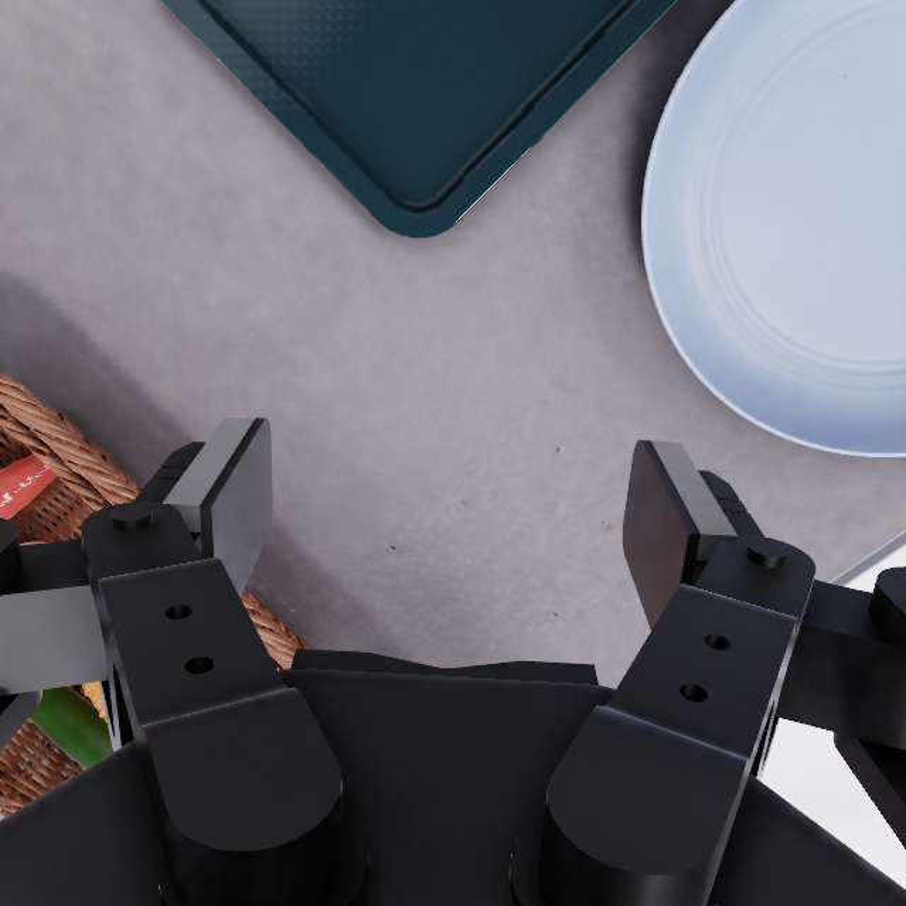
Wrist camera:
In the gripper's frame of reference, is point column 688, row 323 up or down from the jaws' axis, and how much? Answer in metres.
down: 0.026

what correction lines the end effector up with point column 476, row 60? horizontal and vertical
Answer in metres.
right: 0.007, up: 0.071

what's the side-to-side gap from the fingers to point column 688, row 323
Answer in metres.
right: 0.093

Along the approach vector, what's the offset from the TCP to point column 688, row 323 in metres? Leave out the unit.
0.212

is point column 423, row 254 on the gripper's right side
no

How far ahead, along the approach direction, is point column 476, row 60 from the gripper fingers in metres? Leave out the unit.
0.237

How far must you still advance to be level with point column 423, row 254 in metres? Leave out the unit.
0.242

